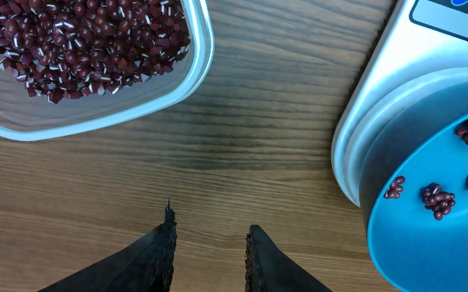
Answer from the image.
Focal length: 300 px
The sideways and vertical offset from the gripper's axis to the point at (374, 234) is 0.117 meters right and 0.057 meters down.
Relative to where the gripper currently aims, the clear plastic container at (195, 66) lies 0.011 meters left and 0.071 meters up.
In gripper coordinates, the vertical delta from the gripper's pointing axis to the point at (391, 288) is 0.214 meters down.
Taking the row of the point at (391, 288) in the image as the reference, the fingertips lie above it.
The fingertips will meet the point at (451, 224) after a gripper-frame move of 0.199 meters right, 0.068 meters down and 0.103 meters forward.
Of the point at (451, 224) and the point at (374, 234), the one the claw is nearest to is the point at (374, 234).
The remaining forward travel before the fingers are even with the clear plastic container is 0.058 meters.
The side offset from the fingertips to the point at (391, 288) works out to 0.209 meters right.
